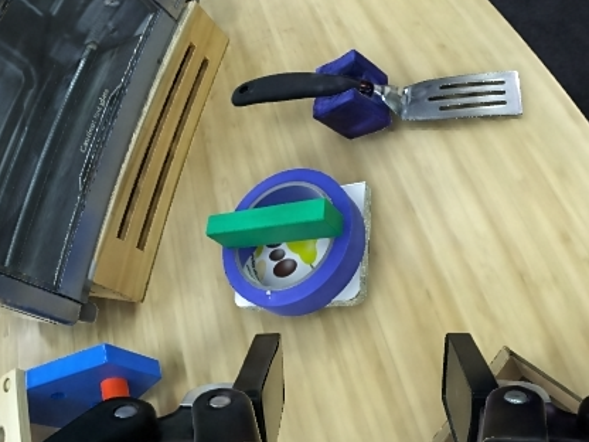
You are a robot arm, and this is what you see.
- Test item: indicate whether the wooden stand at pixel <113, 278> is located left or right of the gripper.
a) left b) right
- a) left
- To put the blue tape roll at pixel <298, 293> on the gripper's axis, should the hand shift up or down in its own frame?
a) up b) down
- b) down
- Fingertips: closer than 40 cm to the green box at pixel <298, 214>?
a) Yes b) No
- a) Yes
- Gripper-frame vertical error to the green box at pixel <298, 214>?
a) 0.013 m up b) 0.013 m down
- a) 0.013 m up
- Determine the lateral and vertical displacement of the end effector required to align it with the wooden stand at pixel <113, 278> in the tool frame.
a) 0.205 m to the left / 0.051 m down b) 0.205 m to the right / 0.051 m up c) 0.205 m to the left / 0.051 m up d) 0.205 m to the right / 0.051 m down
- a) 0.205 m to the left / 0.051 m down
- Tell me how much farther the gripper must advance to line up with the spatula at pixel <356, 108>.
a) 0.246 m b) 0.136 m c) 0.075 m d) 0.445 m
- a) 0.246 m
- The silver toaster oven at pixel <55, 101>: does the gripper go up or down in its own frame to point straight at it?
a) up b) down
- a) up
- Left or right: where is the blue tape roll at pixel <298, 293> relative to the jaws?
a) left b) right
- a) left
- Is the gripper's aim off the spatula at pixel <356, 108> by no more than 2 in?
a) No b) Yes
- a) No
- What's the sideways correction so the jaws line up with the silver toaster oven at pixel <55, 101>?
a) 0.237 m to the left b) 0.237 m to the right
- a) 0.237 m to the left
